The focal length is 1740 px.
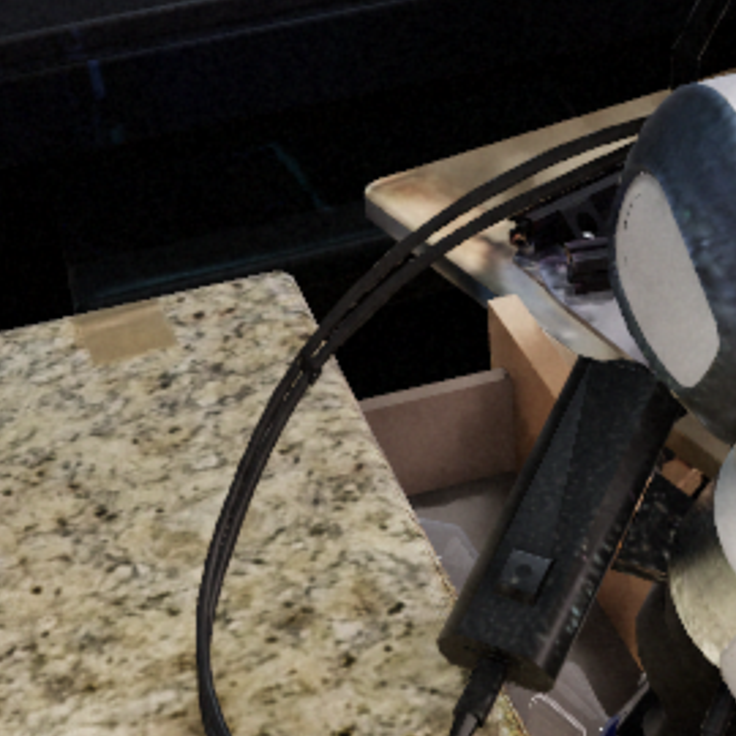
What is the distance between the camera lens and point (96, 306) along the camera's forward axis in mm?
1759

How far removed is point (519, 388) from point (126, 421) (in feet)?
0.797

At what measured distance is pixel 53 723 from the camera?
2.286 ft

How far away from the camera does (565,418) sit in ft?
2.082

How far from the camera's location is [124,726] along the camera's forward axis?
69.2 centimetres

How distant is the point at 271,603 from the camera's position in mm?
750

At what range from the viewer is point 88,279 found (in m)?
1.798

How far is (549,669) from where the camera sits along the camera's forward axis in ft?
1.897

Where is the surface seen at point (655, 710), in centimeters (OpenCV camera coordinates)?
(11.3, 13.3, 67.0)

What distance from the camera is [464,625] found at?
1.921ft

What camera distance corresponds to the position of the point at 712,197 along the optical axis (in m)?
0.522

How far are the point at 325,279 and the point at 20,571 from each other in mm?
1050

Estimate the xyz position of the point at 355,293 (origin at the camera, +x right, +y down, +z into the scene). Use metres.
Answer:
(-0.005, -0.028, 0.676)

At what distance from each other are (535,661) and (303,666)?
6.39 inches

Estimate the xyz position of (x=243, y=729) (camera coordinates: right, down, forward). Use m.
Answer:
(-0.050, 0.144, 0.684)
